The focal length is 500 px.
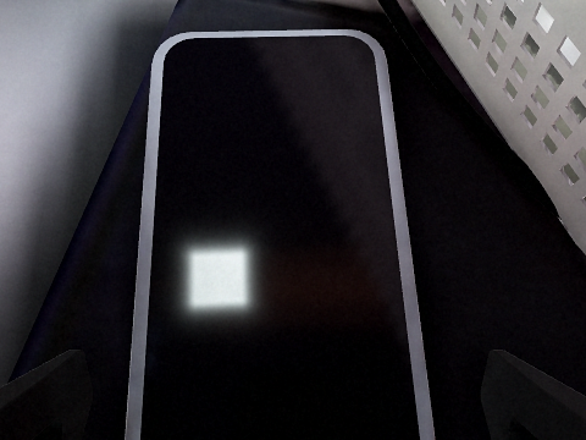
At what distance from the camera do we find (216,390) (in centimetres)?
12.9

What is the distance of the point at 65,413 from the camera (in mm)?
101

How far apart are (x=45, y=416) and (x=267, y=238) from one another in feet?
0.23

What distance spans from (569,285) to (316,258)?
0.254 ft

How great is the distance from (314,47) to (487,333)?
0.10 m

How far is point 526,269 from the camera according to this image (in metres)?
0.15

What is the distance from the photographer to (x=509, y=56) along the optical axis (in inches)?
5.48

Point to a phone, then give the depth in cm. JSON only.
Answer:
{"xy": [250, 286], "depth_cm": 13.9}

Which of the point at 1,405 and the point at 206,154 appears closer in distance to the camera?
the point at 1,405

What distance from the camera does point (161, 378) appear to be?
0.13 meters

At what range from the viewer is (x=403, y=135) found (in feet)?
0.55

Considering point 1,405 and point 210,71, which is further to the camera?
point 210,71

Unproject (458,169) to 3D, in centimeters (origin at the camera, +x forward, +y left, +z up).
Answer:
(16.3, -5.4, 1.7)

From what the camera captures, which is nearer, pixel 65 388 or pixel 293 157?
pixel 65 388

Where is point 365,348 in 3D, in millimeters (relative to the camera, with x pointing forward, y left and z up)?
(133, -19, -34)

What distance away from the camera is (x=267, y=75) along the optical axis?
0.535 ft

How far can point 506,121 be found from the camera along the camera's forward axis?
0.525ft

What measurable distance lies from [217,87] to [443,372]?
110 mm
